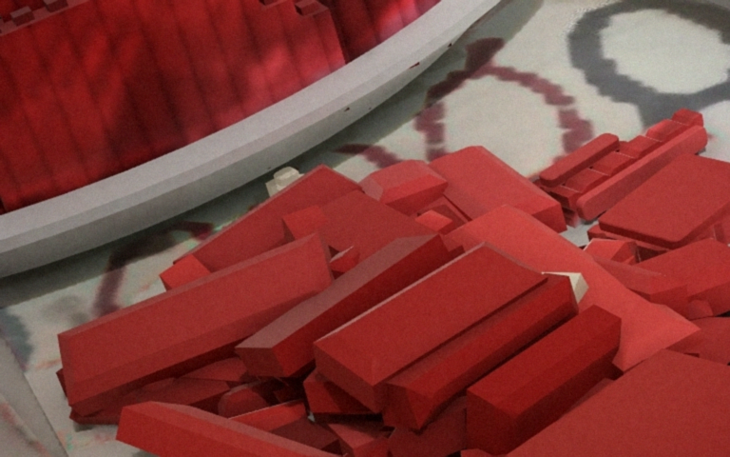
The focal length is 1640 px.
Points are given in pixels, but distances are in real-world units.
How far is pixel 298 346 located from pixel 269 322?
0.021 m

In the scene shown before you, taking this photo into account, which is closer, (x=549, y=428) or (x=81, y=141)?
(x=549, y=428)

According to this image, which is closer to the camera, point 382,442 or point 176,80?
point 382,442

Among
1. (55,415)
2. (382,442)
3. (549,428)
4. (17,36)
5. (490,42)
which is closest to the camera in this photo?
(549,428)

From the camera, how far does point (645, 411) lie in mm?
261

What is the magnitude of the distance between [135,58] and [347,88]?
0.163 ft

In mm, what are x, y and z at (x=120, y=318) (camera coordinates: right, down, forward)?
(-48, 18, 324)

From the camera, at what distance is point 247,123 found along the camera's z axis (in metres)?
0.384

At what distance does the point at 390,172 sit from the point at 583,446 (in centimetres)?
12.7

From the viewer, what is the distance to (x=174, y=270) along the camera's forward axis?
342mm

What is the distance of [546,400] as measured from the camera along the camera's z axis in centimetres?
27.2

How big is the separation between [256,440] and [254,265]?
0.162 feet

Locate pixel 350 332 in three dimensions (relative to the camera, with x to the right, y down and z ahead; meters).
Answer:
(-0.003, 0.018, 0.282)

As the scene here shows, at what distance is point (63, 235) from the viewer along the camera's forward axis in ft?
1.279

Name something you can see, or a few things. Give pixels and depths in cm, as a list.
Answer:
- red brick (515, 335): 28.3 cm

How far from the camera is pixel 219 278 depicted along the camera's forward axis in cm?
32.1

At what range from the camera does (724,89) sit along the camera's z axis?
1.260 ft

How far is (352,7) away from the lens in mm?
404
